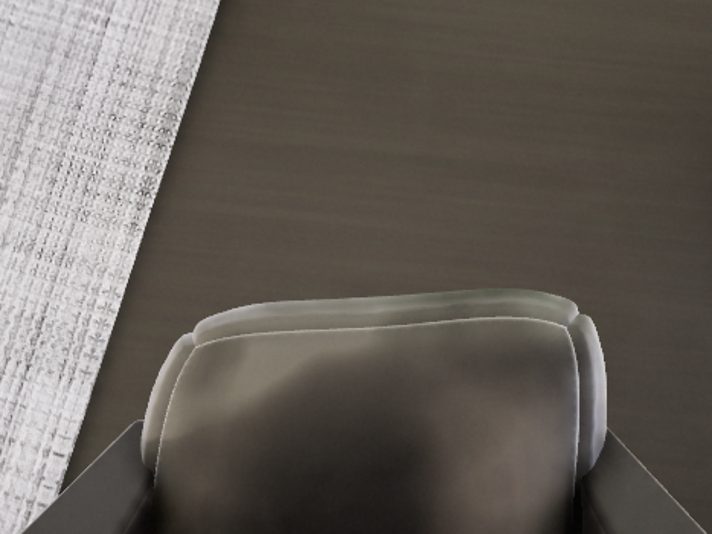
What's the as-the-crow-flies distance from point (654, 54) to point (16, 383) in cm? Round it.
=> 19 centimeters
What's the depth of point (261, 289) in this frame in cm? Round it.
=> 29 centimeters
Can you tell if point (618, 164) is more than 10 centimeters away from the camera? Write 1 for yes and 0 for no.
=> 1
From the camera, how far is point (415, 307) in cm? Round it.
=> 12 centimeters
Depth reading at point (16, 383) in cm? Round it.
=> 29 centimeters
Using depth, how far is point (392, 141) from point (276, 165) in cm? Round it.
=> 3 centimeters
